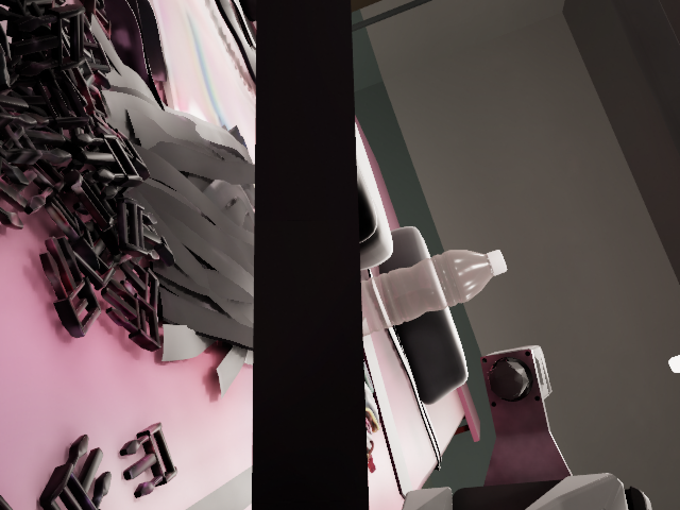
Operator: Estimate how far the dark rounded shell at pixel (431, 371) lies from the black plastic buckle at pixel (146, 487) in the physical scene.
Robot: 51.8 inches
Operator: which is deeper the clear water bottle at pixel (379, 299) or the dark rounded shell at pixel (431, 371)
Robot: the dark rounded shell
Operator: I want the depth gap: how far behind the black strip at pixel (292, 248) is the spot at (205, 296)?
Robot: 11.2 inches
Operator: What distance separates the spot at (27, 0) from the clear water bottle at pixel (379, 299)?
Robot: 27.8 inches
